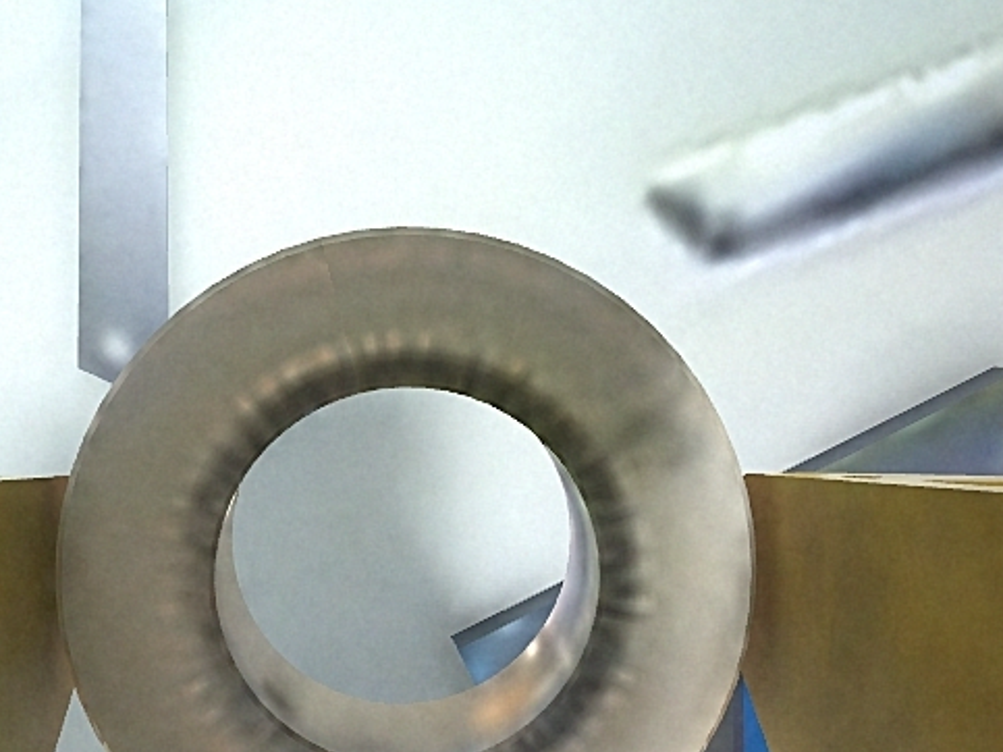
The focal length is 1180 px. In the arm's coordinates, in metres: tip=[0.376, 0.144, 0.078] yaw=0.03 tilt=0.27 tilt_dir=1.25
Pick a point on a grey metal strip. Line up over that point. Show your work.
Grey metal strip: at (129, 266)
Going straight down, the gripper lands at: (329, 412)
Gap right in the picture ≈ -0.036 m
Gap up in the picture ≈ 0.027 m
Picture right, in the arm's axes = (cos(yaw), sin(yaw)) = (cos(0.03), sin(0.03)) = (1.000, 0.030)
Picture up, in the arm's axes = (-sin(yaw), cos(yaw)) = (-0.030, 1.000)
Move = gap right * picture right + gap up * picture up = -0.036 * (1.000, 0.030) + 0.027 * (-0.030, 1.000) = (-0.037, 0.026) m
Target = tip + move = (0.376, 0.144) + (-0.037, 0.026) = (0.339, 0.170) m
Length of the move = sqrt((-0.037)^2 + 0.026^2) = 0.045 m
Lined up before the move (within 0.02 m)? 0.045 >= 0.02, so no
